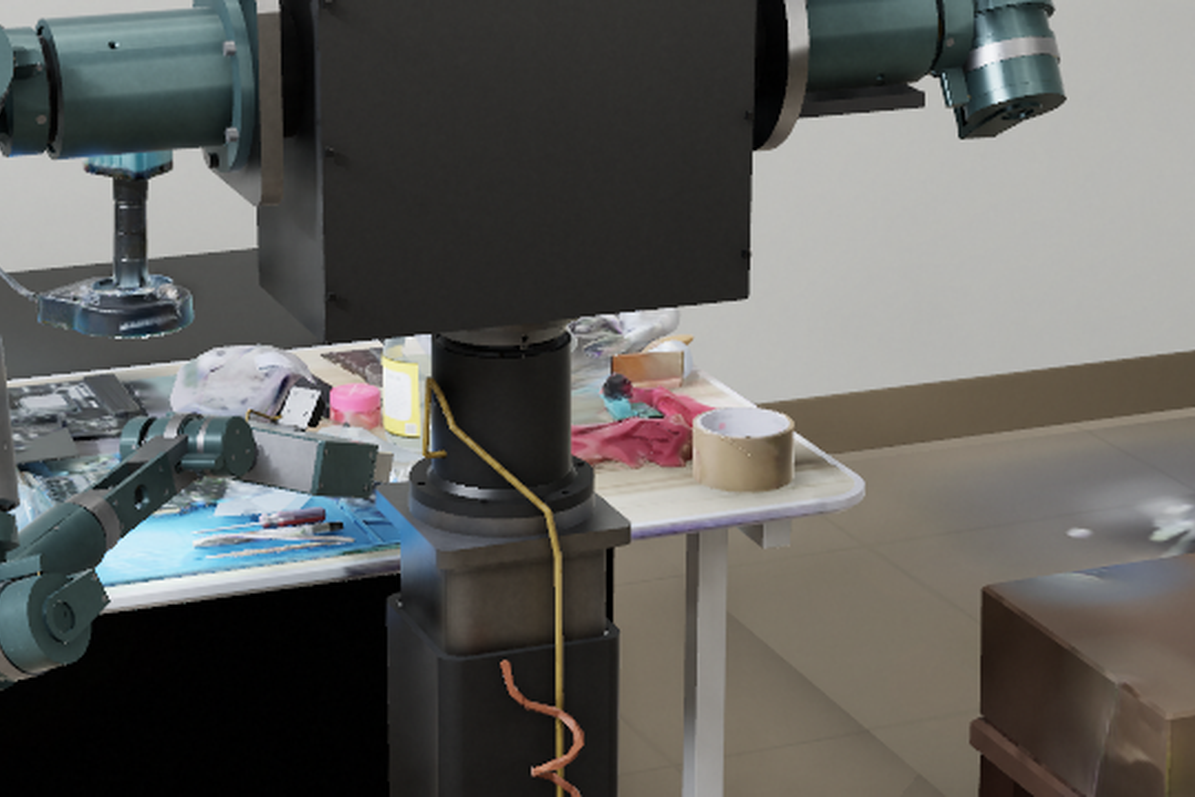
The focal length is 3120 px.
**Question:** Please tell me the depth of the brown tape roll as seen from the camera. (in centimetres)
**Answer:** 271 cm.

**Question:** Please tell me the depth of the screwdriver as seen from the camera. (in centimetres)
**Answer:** 263 cm.

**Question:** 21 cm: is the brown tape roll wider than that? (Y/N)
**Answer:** N

